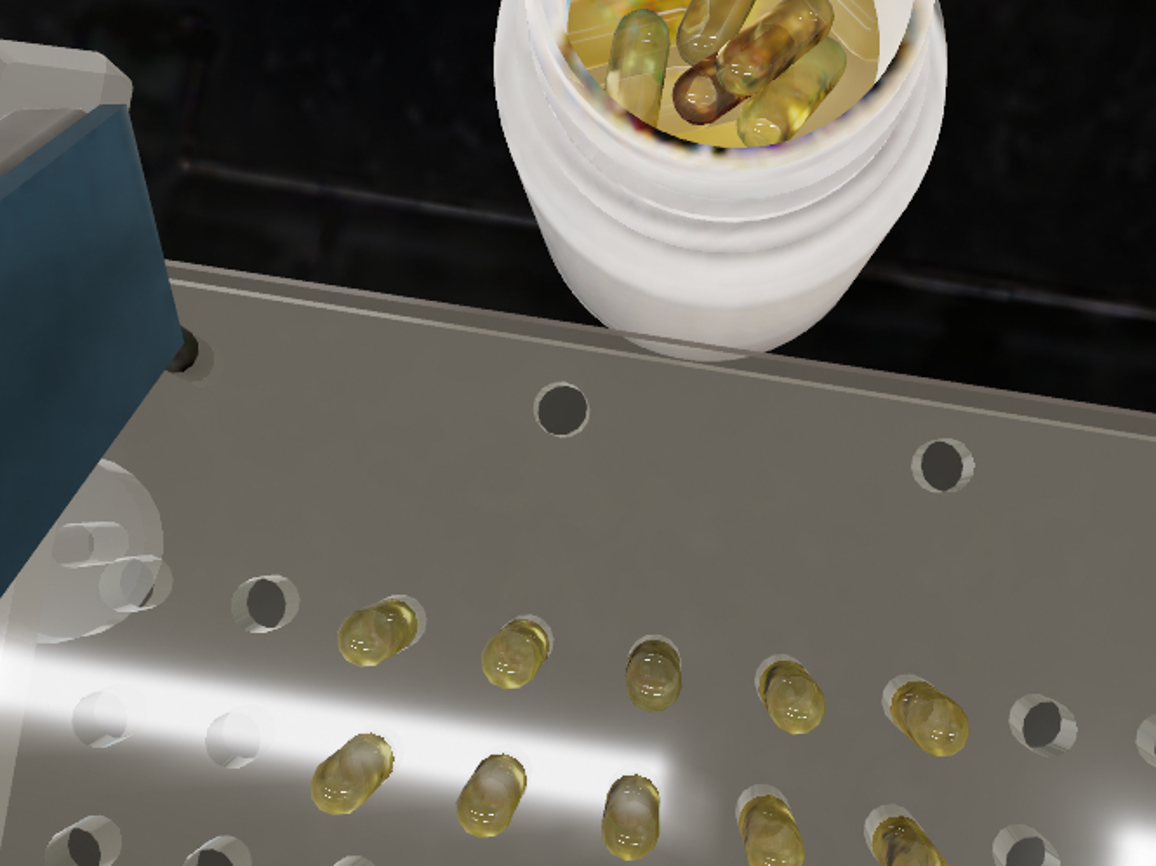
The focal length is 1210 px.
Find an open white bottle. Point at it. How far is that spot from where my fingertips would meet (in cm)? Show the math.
Where the fingertips would meet: pixel (665, 215), depth ≈ 9.6 cm
Open white bottle: pixel (755, 221), depth ≈ 12.2 cm
Ahead = object depth − fingertip depth = 12.2 − 9.6 = 2.6 cm
Right of the fingertips ≈ 0.9 cm
Down from the fingertips ≈ -0.3 cm
Distance = √(ahead² + right² + down²) = √(2.6² + 0.9² + (-0.3)²) = 2.8 cm
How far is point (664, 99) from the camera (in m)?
0.13
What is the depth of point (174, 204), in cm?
18.1
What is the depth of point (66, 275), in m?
0.08
